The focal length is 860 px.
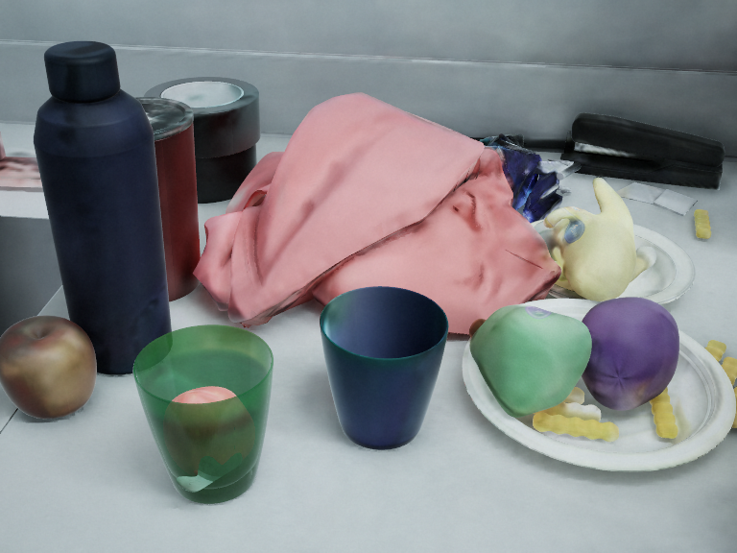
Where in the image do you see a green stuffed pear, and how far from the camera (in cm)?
[506,348], 52.8 cm

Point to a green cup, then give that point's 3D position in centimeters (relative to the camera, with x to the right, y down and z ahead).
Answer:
(232, 439), at (-7.4, 8.8, 46.9)

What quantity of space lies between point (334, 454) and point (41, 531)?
0.174 m

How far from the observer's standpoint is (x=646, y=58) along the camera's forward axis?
0.928m

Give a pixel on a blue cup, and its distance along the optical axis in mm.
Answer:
(357, 328), 561 mm

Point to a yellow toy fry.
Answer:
[581, 427]

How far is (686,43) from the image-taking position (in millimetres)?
916

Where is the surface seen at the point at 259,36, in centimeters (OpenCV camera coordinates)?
(-12.1, -26.7, 96.1)

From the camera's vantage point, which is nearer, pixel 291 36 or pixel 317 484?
pixel 317 484

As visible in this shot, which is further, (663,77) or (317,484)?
(663,77)

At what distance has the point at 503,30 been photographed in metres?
0.929

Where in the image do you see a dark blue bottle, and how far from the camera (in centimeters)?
[95,201], 53.6 centimeters

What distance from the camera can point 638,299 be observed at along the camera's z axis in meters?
0.590

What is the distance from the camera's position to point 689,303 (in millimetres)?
698

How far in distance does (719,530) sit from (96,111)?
43.8cm

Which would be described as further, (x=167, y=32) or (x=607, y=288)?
(x=167, y=32)

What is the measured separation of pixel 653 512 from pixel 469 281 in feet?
0.733

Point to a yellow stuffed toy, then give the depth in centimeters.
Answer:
(572, 245), 67.4 centimeters

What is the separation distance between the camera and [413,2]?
925 mm

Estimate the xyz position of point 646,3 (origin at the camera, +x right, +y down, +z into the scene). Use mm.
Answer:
(290, -285, 900)

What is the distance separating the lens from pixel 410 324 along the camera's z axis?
559 mm

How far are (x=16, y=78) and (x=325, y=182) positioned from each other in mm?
532

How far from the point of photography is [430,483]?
0.517 m
